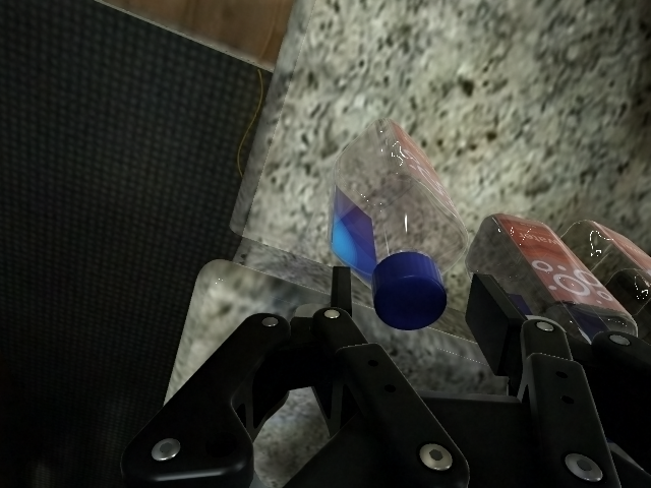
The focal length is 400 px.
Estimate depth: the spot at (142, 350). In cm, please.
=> 169.7 cm, roughly.
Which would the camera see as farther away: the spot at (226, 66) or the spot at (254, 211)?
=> Farther: the spot at (226, 66)
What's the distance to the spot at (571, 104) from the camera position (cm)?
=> 28.8 cm, roughly.
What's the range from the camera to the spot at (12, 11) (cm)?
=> Roughly 107.8 cm from the viewpoint.
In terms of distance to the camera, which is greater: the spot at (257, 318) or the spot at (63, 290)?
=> The spot at (63, 290).
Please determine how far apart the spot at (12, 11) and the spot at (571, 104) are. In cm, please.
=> I get 138.4 cm.
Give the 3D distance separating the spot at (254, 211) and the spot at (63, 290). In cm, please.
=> My estimate is 155.0 cm.
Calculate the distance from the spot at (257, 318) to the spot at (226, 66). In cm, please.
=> Roughly 115.7 cm in a straight line.
